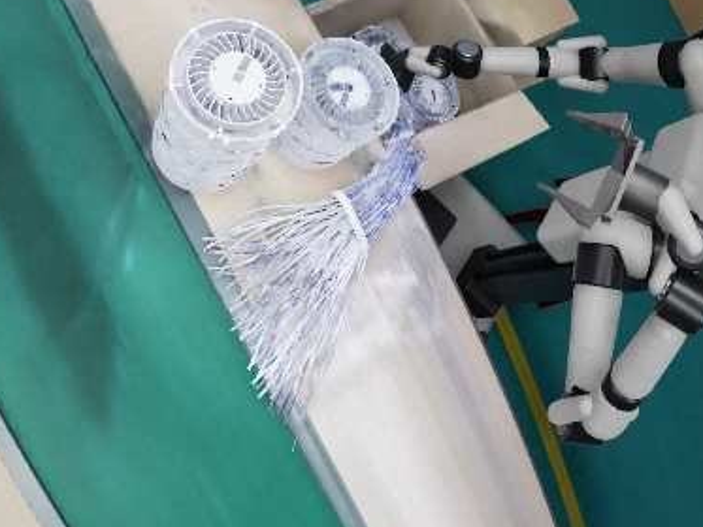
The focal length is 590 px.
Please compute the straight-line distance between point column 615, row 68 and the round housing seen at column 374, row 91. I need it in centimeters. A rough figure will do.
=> Taking depth into account, point column 615, row 68 and the round housing seen at column 374, row 91 are 56 centimetres apart.
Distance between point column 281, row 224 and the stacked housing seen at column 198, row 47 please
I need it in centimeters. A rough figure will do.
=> distance from point column 281, row 224 to the stacked housing seen at column 198, row 47 is roughly 34 centimetres
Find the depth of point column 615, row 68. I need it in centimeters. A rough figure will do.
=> The estimated depth of point column 615, row 68 from the camera is 104 centimetres.
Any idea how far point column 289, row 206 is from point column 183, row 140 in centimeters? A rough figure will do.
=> Point column 289, row 206 and point column 183, row 140 sit about 26 centimetres from each other.
